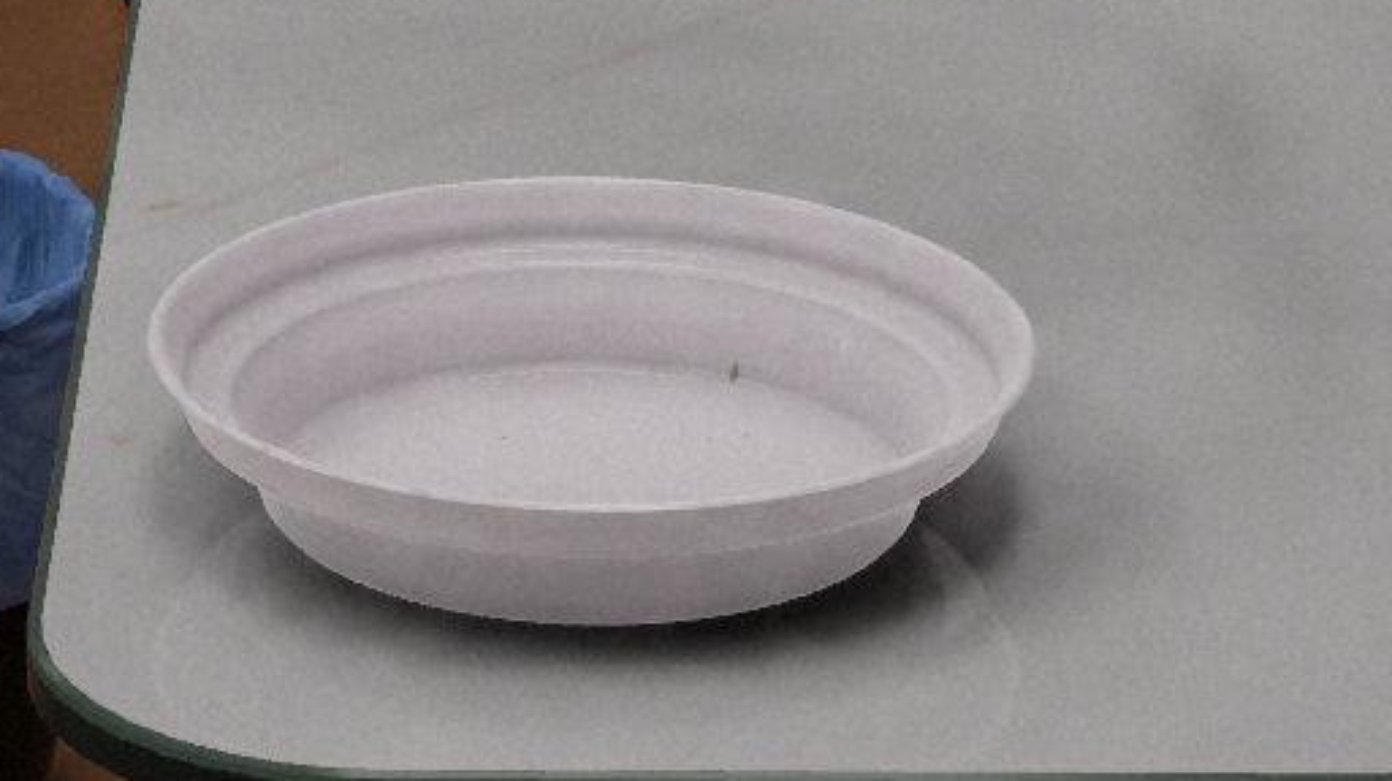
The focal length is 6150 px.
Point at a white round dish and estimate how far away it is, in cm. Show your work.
Location: (796, 348)
Opposite edges: (179, 399), (1016, 399)
Apparent span = 1016 − 179 = 837 px
Physical span ≈ 8.7 cm
Depth = focal length × physical span ÷ apparent span = 6150 × 8.7 ÷ 837 = 63.9 cm
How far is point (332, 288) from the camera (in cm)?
66.6
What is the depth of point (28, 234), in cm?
223.9
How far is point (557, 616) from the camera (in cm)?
61.2
